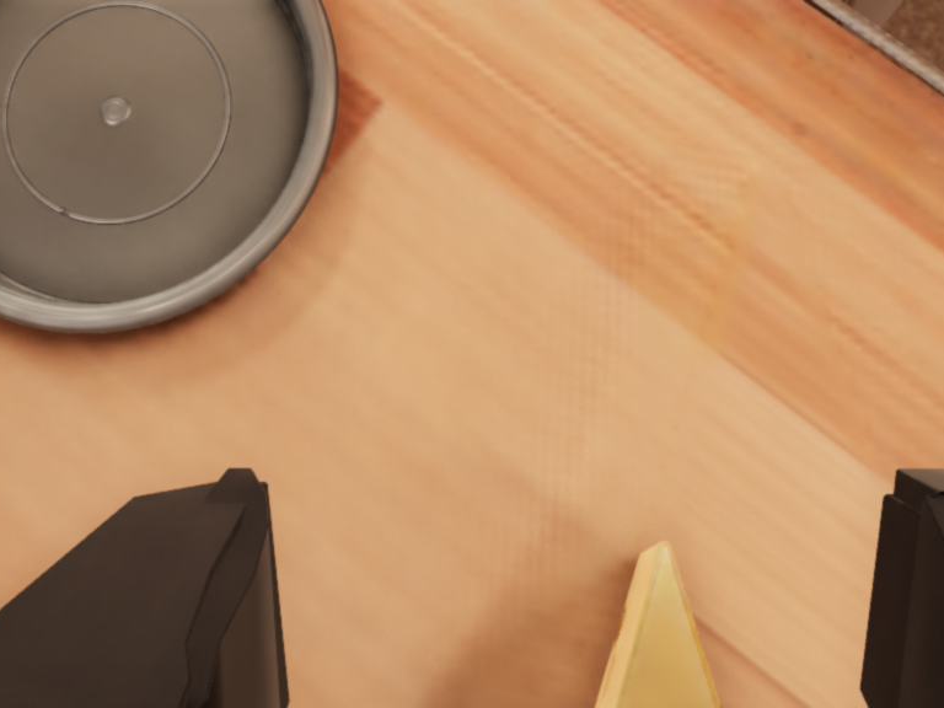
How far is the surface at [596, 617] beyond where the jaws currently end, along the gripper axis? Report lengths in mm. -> About 51 millimetres
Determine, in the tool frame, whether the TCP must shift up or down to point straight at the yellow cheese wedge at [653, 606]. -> Down
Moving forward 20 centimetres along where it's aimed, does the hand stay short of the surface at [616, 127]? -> No
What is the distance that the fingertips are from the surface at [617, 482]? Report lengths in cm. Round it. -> About 6 centimetres
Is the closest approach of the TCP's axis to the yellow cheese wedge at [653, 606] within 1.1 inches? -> Yes
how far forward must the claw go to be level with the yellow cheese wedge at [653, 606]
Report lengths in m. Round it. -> About 0.02 metres
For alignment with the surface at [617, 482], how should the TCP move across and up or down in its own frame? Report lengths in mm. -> Right by 8 millimetres, down by 15 millimetres
